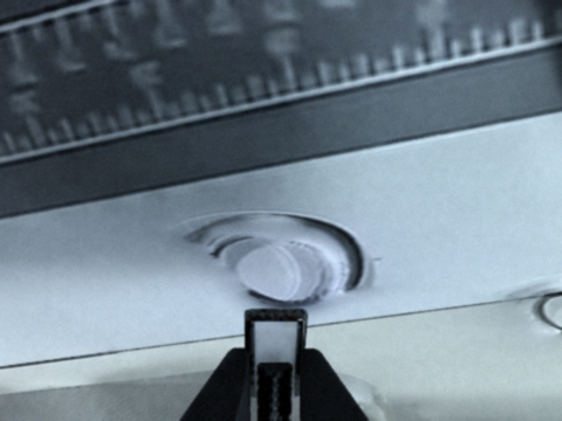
1. Does the surface at column 449, row 322 appear closer to the camera than the surface at column 172, row 404 in this picture? Yes or no?
yes
2. Is the surface at column 43, row 373 farther from the camera than the surface at column 212, row 416, or is it the other way around? Reply in plain English.
Between the surface at column 43, row 373 and the surface at column 212, row 416, the greater distance from the camera belongs to the surface at column 43, row 373.
3. is the surface at column 523, row 392 nearer to camera compared to the surface at column 340, row 343
Yes or no?
no
4. Checking: how far is the surface at column 480, row 414 from my camera right now, in mm? Reply in plain English.
The estimated depth of the surface at column 480, row 414 from the camera is 275 mm.
